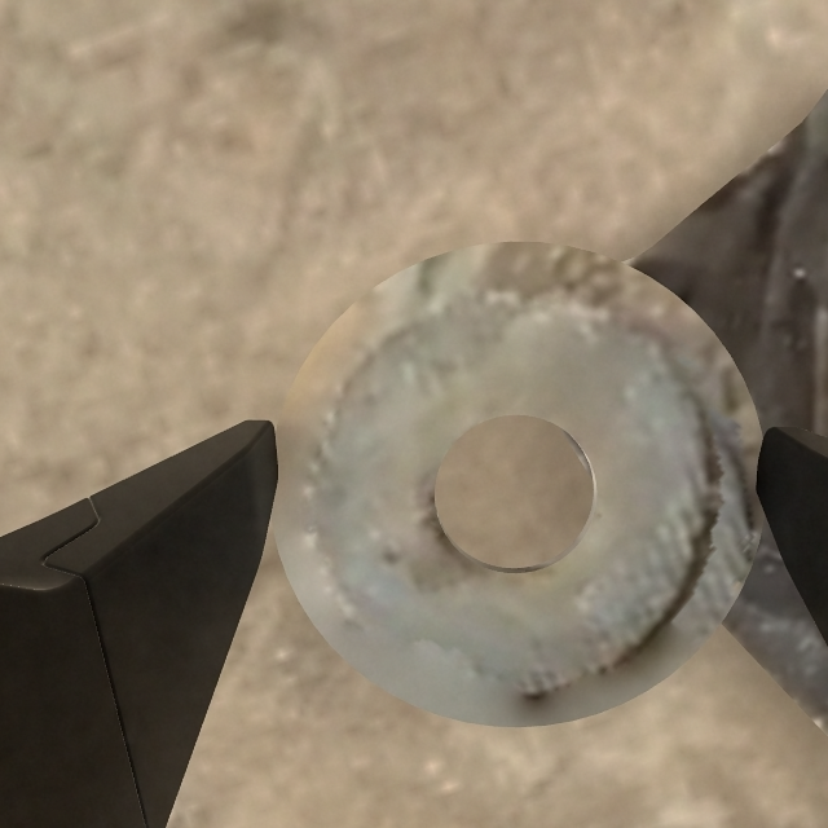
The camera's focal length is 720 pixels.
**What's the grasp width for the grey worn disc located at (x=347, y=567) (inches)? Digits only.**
2.9

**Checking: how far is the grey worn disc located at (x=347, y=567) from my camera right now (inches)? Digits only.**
4.5

